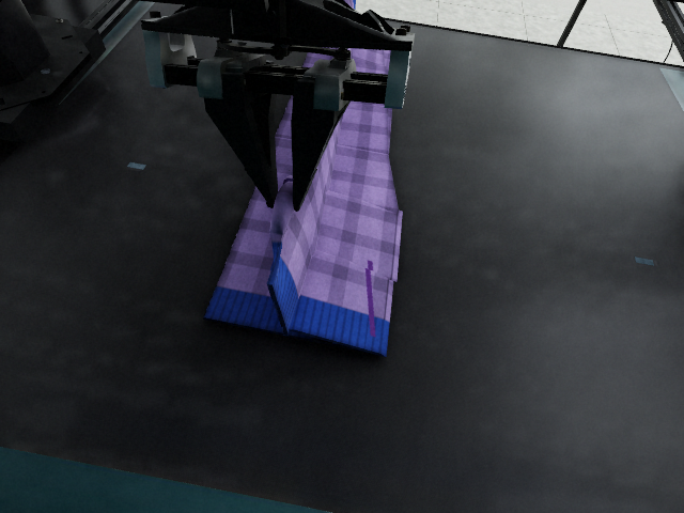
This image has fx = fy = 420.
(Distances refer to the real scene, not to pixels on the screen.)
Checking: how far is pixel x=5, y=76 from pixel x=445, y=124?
The 3D distance between pixel x=5, y=76 and pixel x=445, y=124 comes to 0.502 m.
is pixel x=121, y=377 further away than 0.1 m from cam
yes
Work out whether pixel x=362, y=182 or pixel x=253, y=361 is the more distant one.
Of pixel x=362, y=182 and pixel x=253, y=361, the more distant from the viewpoint is pixel x=362, y=182.
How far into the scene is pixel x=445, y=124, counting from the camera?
Looking through the camera, pixel x=445, y=124 is about 0.544 m away.
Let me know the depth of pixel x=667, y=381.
In camera coordinates, pixel x=667, y=381 has a depth of 0.371 m.
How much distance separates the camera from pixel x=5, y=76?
Pixel x=5, y=76 has a depth from the camera of 0.454 m.
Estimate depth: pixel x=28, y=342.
Measured from the camera, pixel x=28, y=342 is 0.351 m away.
